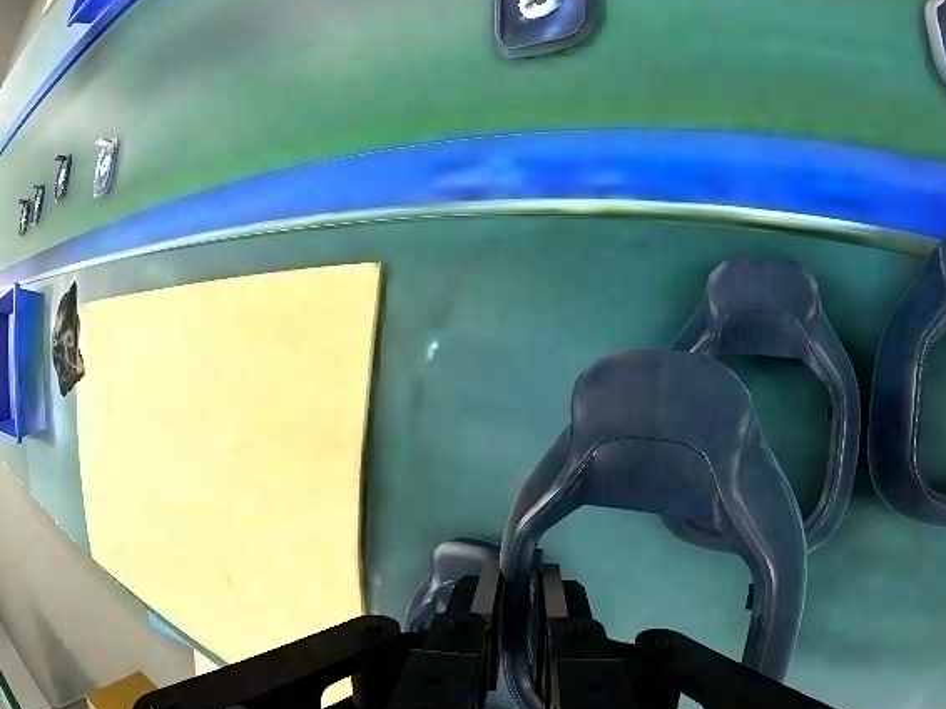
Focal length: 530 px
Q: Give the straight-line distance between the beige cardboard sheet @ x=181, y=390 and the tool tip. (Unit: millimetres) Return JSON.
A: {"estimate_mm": 365}
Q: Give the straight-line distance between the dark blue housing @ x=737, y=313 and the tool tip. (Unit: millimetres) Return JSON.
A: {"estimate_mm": 130}
